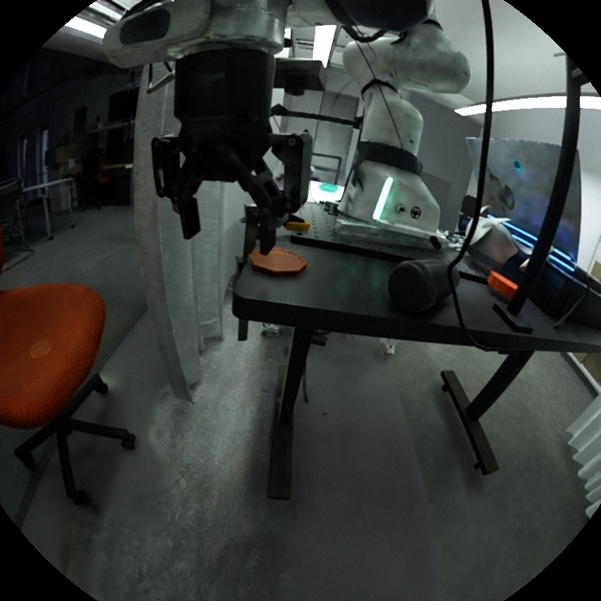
* **estimated 3D distance, the orange octagonal block at (273, 266) to the dark grey cylinder at (419, 287) (metres):** 0.148
* **the spot at (329, 357) / the spot at (203, 97) distance (metres):** 1.309
* **the orange octagonal block at (273, 266)/the orange office chair at (67, 325) closer to camera:** orange octagonal block
* **distance from camera to the dark grey cylinder at (419, 287) (metres):** 0.211
* **distance from the spot at (426, 483) to the orange office chair at (67, 325) (metres):** 1.311
* **the spot at (329, 357)/the spot at (376, 68) farther from lens:** spot at (329, 357)
* **the spot at (345, 417) depth (metres):** 1.005
* **nearest to cam (the spot at (203, 97)|the spot at (552, 291)):** spot at (203, 97)
